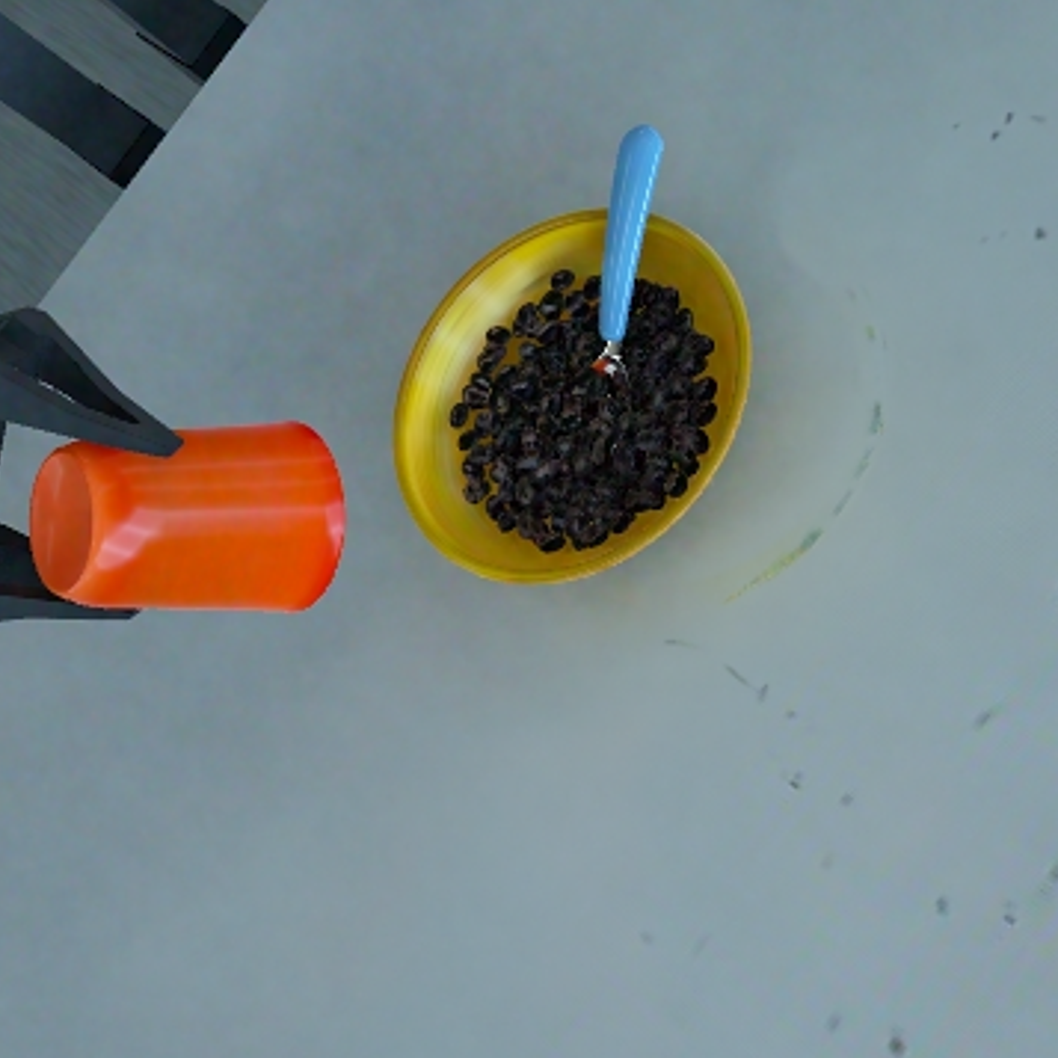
Prompt: Exceeds 29 millimeters in width: the red cup seen at (134,511)? (Y/N)
Response: Y.

Prompt: What's the distance to the red cup seen at (134,511) from the camera position?
Response: 468 millimeters.

Prompt: From end to end, how long is the red cup seen at (134,511)?
Response: 103 millimeters.

